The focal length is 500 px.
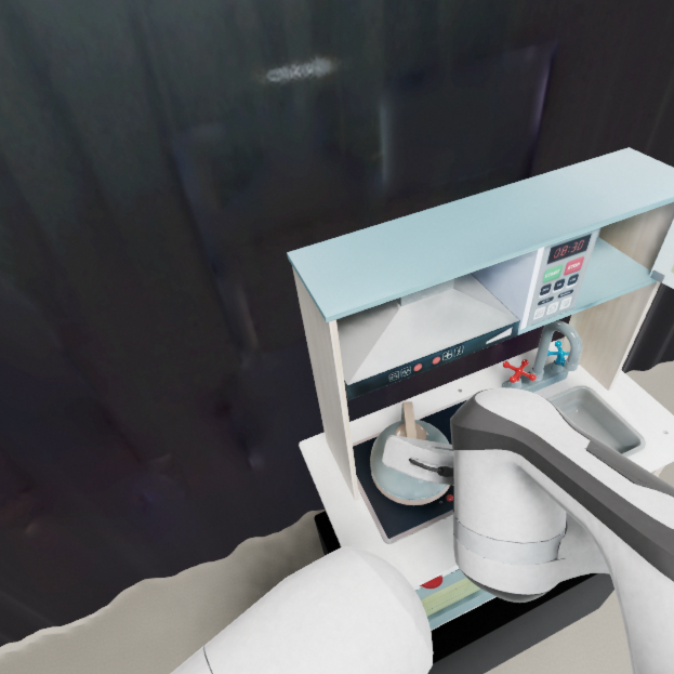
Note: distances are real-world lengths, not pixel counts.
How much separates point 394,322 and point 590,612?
121.3cm

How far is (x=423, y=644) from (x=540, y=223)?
0.462 metres

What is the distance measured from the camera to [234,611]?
1421mm

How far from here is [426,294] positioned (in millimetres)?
581

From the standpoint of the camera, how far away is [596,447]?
35.3cm

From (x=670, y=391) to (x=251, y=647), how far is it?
1.994 m

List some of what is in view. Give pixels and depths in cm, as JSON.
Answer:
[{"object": "faucet spout", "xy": [543, 344], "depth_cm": 82.1}]

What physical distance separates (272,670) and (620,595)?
19.8cm

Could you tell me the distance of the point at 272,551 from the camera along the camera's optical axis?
1.536 m

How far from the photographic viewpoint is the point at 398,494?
0.729 meters

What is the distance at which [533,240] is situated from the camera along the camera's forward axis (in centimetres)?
55.5

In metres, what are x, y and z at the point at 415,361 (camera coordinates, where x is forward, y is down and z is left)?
(0.608, 0.031, -0.097)

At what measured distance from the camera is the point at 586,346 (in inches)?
34.93

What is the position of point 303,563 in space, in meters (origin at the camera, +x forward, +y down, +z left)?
(1.500, 0.686, 0.102)

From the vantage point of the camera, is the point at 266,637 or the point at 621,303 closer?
the point at 266,637

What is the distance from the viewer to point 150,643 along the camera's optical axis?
1384 millimetres

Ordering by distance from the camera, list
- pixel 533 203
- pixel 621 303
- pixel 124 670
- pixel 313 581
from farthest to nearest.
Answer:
pixel 124 670 → pixel 621 303 → pixel 533 203 → pixel 313 581

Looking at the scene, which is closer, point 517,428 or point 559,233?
point 517,428
